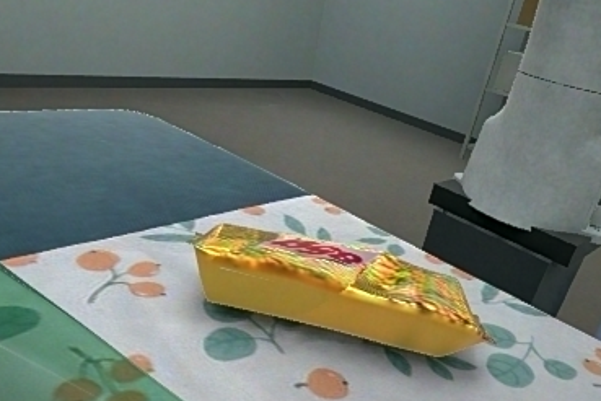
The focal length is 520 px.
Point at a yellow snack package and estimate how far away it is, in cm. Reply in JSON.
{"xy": [398, 295], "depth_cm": 30.3}
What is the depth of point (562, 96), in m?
0.50
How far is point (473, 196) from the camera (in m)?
0.57
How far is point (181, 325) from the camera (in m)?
0.32
